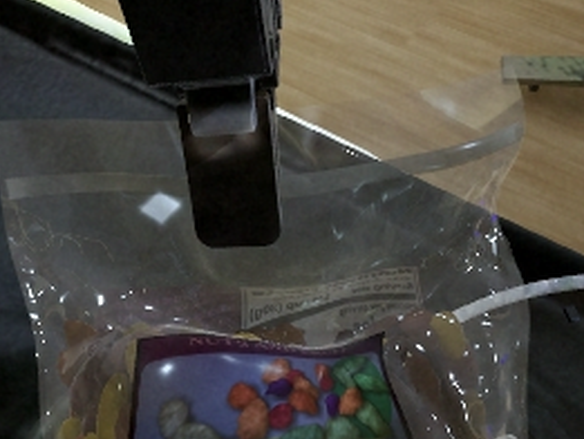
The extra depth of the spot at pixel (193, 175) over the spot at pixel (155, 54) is 3.8 centimetres.
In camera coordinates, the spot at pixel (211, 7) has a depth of 12.2 centimetres.
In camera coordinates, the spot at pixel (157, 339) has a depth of 17.7 centimetres.
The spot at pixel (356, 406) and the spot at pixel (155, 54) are 9.6 centimetres apart.
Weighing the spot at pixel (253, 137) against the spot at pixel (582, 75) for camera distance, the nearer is the spot at pixel (253, 137).
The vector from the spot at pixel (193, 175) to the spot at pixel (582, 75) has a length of 162.4 centimetres.
